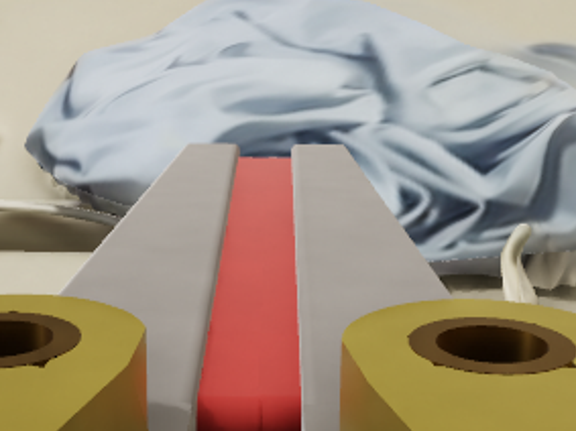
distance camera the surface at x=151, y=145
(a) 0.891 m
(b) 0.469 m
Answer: b
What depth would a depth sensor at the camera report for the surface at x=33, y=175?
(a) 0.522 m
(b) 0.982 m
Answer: a
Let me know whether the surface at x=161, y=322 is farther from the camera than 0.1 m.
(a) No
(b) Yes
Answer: a
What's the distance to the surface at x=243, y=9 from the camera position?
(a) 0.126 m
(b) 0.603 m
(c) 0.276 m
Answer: b
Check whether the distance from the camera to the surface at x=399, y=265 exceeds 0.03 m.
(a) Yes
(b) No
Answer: a
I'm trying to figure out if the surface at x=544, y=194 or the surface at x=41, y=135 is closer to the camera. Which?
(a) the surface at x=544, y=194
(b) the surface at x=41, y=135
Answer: a
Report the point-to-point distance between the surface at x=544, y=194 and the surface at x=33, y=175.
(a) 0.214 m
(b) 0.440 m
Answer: a
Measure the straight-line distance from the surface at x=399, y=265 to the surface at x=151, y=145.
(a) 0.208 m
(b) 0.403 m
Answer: b
